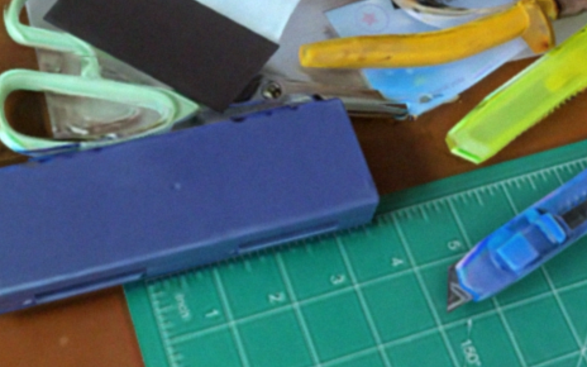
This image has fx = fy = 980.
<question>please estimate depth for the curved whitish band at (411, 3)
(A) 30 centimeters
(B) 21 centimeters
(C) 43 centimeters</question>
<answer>(C)</answer>
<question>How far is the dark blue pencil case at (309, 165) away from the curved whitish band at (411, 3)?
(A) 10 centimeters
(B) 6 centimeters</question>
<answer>(A)</answer>
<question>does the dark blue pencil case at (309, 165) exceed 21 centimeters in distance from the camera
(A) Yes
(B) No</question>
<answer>(A)</answer>
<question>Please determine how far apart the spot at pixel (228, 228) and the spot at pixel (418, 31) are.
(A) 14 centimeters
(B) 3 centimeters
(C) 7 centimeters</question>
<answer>(A)</answer>
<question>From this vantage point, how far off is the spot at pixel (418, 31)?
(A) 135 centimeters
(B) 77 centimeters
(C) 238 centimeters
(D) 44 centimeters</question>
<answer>(D)</answer>
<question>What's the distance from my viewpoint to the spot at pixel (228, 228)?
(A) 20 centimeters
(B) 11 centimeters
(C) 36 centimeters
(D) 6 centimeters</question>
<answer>(C)</answer>
